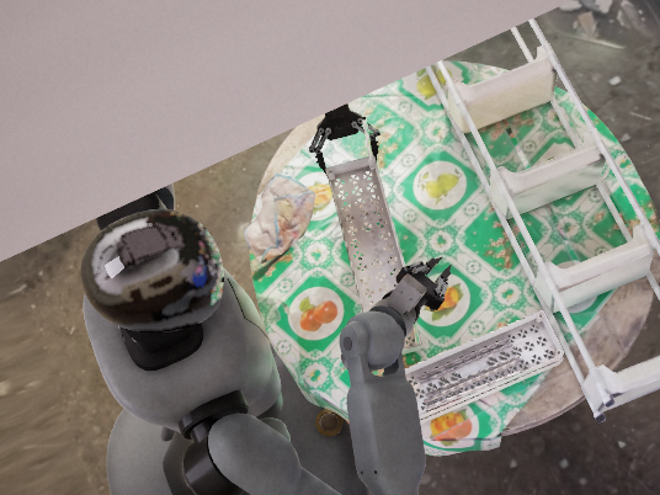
- what depth is the large perforated tray at 368,238 at
A: 2.9 ft B: 1.9 ft C: 4.5 ft D: 6.8 ft
- D
- Which is closest to the camera between the surface at 234,320 and the surface at 152,463?
A: the surface at 152,463 B: the surface at 234,320
- B
- Give me the range from the camera to the surface at 564,291.
A: 3.5 ft B: 6.8 ft
- B
- Tell me how far into the scene the patterned rag at 270,238 sits, measured from the camera.
A: 7.6 ft B: 4.2 ft
- A
- I'd like the distance from the camera to the surface at 470,160.
A: 4.3 ft B: 7.7 ft C: 2.5 ft D: 13.5 ft
- B
- Does the camera see the surface at 381,256 at a greater distance than the surface at 136,484?
A: No B: Yes
- A
- Determine the distance from the large perforated tray at 368,238 to the surface at 136,484.
A: 4.4 ft B: 2.7 ft C: 1.7 ft D: 1.0 ft
- B
- Please report the distance between the lens and the surface at 347,173.
A: 13.6 ft B: 26.2 ft C: 50.7 ft D: 7.0 ft
- D
